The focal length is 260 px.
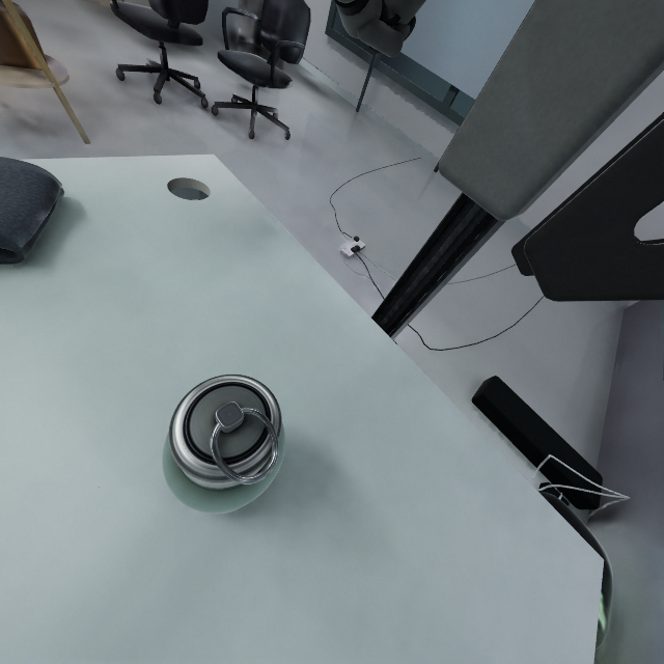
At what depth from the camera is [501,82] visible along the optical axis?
372 millimetres

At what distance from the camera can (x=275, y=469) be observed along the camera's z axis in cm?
15.6

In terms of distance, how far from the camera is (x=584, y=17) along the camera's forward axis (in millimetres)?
302

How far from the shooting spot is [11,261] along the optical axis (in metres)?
0.255

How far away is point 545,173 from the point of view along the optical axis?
37.9 centimetres

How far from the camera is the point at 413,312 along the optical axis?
801mm

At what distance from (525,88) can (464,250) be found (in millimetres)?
293

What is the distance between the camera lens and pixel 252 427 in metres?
0.124

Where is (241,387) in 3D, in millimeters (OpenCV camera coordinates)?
(-46, 28, 133)

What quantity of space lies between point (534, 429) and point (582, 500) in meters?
0.326

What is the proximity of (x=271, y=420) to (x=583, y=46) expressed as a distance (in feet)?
1.762

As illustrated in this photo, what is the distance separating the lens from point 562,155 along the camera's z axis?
36.0cm

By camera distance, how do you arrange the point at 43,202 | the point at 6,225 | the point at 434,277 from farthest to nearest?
the point at 434,277, the point at 43,202, the point at 6,225

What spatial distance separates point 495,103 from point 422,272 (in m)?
0.365

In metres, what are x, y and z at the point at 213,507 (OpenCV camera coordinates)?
(-0.063, 0.094, 0.139)

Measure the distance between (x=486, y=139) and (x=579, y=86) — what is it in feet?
0.353

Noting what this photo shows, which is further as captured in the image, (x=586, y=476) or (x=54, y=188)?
(x=586, y=476)

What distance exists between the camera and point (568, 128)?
344 mm

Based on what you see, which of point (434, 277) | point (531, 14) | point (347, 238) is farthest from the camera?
point (347, 238)

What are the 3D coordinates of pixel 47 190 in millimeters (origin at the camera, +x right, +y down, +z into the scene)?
(-308, -153, 282)

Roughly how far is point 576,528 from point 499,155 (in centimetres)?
120.3

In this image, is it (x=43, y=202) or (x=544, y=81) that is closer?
(x=43, y=202)
